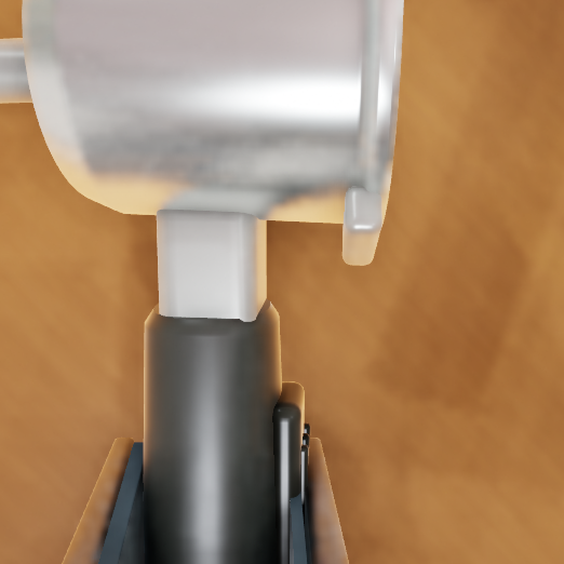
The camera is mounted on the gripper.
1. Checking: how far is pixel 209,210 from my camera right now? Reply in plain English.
Its depth is about 8.9 cm.
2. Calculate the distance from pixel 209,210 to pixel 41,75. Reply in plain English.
Estimated: 3.1 cm.
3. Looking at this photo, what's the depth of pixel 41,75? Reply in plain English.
Somewhere near 7.3 cm.
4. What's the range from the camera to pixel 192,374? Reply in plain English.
About 9.0 cm from the camera.
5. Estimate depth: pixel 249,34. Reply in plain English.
It's 6.7 cm away.
